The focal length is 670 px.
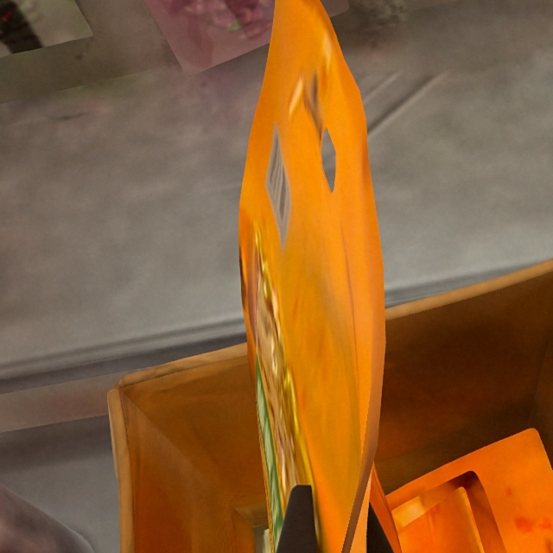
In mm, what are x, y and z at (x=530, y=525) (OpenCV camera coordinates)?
(139, 136, 364)

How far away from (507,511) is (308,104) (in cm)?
32.9

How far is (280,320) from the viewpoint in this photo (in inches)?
6.24

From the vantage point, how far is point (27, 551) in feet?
1.399

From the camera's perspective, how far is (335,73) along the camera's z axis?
3.88 inches

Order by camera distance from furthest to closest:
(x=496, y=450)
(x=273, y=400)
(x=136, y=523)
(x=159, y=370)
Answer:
(x=496, y=450), (x=159, y=370), (x=136, y=523), (x=273, y=400)

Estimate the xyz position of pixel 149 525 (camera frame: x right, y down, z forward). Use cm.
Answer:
(-5.6, 11.0, 29.4)

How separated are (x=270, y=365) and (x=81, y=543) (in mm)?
414

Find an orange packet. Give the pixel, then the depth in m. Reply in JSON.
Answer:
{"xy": [316, 428], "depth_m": 0.120}

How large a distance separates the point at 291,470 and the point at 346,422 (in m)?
0.049

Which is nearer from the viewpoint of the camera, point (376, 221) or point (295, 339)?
point (376, 221)

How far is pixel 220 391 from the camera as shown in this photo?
337mm

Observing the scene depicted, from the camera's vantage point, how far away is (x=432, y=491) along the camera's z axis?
0.357 m

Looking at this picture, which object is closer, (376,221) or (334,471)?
(376,221)

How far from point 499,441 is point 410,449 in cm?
6.0

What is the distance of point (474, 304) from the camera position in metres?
0.317

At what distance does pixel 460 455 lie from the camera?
46.3cm

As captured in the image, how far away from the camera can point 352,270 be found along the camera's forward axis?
0.266 feet
